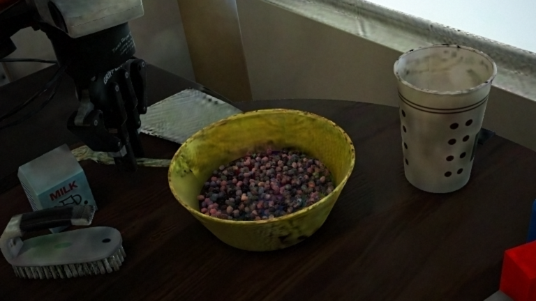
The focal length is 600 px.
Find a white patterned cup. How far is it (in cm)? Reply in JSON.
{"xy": [443, 108], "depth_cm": 51.8}
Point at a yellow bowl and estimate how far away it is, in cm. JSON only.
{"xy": [269, 133], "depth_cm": 62.9}
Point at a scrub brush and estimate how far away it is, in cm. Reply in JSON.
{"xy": [38, 249], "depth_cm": 55.2}
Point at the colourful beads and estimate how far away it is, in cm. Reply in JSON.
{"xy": [246, 166], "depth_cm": 61.0}
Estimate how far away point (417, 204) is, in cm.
57.5
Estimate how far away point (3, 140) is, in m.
1.450
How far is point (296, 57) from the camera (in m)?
1.601
